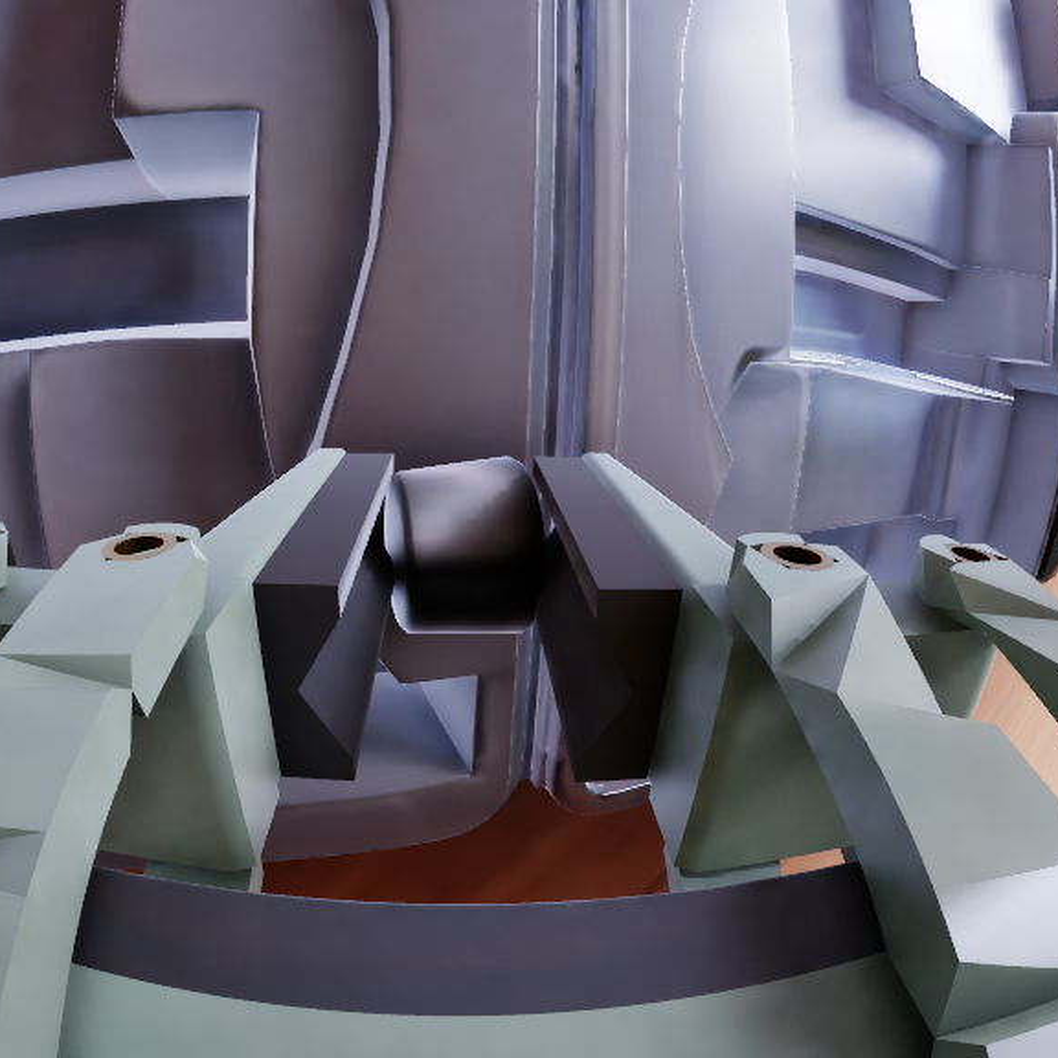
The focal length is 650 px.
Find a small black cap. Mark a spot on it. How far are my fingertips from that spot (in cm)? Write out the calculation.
Where the fingertips would meet: pixel (462, 523), depth ≈ 10.1 cm
Small black cap: pixel (467, 533), depth ≈ 9.0 cm
Ahead = object depth - fingertip depth = 9.0 - 10.1 = -1.1 cm
Right of the fingertips ≈ 0.1 cm
Down from the fingertips ≈ 0.2 cm
Straight-line distance = √(ahead² + right² + down²) = √((-1.1)² + 0.1² + 0.2²) = 1.1 cm
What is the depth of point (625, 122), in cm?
10.4
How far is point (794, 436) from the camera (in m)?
0.18
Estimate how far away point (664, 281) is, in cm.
12.2
